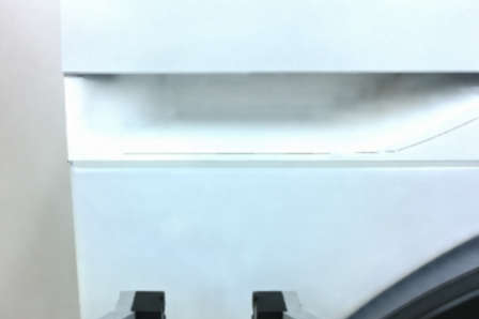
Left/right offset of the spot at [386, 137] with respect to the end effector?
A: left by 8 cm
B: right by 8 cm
B: right by 8 cm

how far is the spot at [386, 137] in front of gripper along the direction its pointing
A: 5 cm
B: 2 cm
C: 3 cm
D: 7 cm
D: 7 cm

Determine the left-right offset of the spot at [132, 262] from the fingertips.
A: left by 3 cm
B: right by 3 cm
A: left by 3 cm

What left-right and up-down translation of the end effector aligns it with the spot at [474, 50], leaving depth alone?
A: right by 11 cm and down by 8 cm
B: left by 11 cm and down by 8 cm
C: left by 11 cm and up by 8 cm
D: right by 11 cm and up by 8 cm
D: right by 11 cm and up by 8 cm

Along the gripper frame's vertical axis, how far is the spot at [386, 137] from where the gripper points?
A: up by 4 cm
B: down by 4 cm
A: up by 4 cm

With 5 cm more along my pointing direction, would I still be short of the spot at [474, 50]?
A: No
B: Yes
B: Yes

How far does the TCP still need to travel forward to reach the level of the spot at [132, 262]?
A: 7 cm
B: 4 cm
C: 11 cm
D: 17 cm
A: 7 cm

